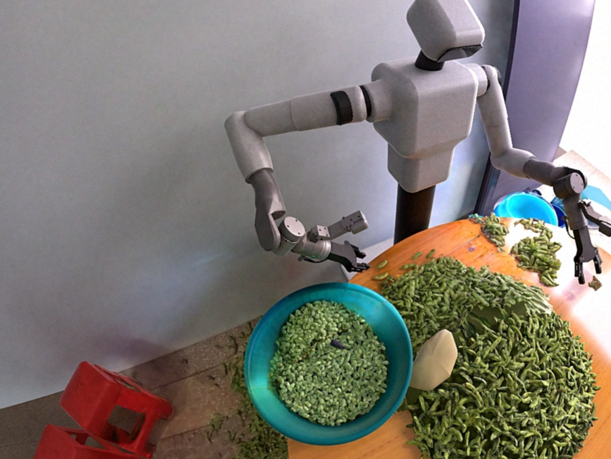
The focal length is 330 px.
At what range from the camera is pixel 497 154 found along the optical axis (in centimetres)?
92.0

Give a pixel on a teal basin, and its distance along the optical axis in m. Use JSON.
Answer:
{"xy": [315, 392], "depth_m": 0.749}

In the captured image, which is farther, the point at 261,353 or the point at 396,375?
the point at 261,353

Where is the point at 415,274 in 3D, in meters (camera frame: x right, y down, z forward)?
(0.332, 0.140, 0.942)

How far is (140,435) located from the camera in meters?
1.265

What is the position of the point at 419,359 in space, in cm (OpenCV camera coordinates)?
(28.0, 32.5, 73.3)

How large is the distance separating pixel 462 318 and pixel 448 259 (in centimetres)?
26.2

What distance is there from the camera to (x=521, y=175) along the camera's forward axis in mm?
835

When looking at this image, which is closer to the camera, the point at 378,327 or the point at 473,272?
the point at 378,327

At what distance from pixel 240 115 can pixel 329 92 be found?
0.242 meters

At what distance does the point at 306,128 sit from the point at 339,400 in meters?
0.674

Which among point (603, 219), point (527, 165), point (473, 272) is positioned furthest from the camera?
point (473, 272)

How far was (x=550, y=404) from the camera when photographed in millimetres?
553

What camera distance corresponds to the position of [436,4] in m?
0.526

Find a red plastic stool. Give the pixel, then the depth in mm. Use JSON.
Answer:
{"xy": [93, 405], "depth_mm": 1067}

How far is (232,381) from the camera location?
5.141 ft

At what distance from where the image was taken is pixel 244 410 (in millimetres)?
1451

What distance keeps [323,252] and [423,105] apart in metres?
0.428

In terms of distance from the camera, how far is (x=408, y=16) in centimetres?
59.7
